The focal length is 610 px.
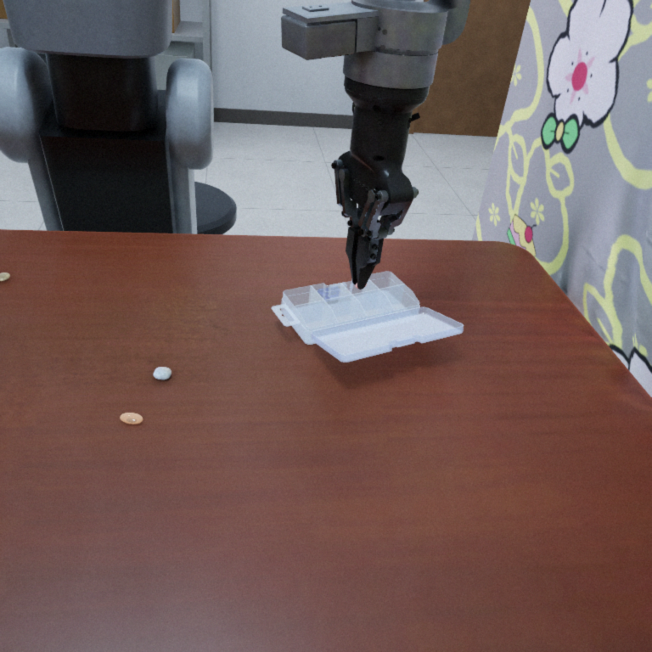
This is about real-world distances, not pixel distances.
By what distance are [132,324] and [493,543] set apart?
0.390 m

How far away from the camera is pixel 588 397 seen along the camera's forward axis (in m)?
0.577

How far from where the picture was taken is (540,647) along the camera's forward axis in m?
0.373

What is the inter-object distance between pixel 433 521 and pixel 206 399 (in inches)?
8.49

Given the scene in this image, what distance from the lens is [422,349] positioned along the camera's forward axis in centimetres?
61.7

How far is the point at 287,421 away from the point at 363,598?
16.7cm

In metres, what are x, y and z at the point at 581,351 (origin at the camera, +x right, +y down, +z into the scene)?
(0.269, 0.026, 0.640)

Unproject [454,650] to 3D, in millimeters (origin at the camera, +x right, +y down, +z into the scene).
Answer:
(78, 196, 366)

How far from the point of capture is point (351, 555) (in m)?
0.414

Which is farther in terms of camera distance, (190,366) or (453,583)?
(190,366)

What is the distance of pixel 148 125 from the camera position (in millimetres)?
788

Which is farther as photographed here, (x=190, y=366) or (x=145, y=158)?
(x=145, y=158)

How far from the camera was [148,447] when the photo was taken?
1.563ft

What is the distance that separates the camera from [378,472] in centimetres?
47.7

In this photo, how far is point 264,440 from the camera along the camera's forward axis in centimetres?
49.4

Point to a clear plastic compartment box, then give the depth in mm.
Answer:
[311,315], 628 mm

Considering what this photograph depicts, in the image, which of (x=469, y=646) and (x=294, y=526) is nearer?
(x=469, y=646)

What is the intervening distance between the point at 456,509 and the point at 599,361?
274 mm
